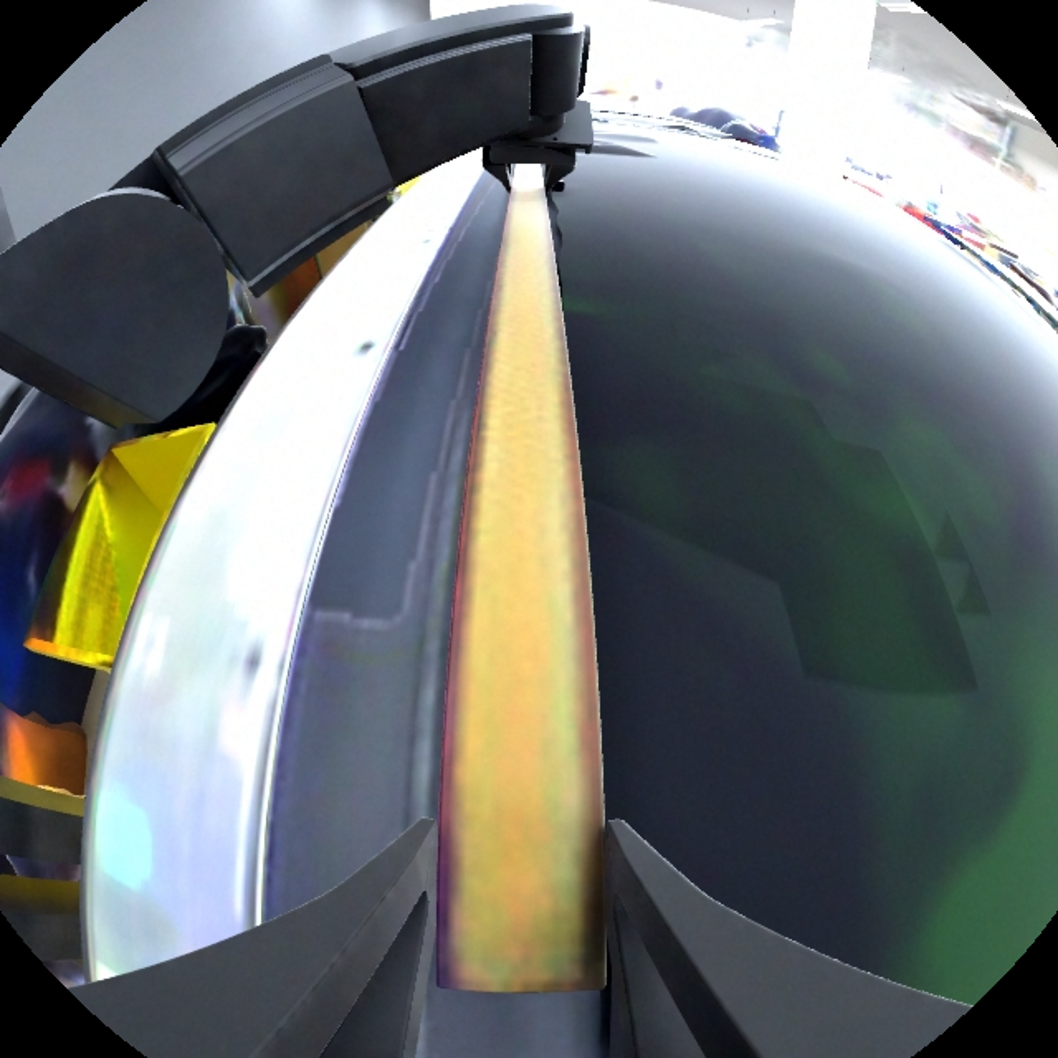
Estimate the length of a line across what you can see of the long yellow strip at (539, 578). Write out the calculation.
True size ≈ 3.2 cm
Opposite edges: (455, 578), (590, 578)
Size in pixels = 590 − 455 = 135 px
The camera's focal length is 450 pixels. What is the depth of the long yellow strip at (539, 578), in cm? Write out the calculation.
Depth = focal length × true size / size in pixels = 450 × 3.2 / 135 = 10.7 cm
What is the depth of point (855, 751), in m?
0.12
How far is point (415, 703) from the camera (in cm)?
13.7
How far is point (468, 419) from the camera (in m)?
0.21
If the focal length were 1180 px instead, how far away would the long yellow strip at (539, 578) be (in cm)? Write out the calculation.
Depth = focal length × true size / size in pixels = 1180 × 3.2 / 135 = 28.0 cm
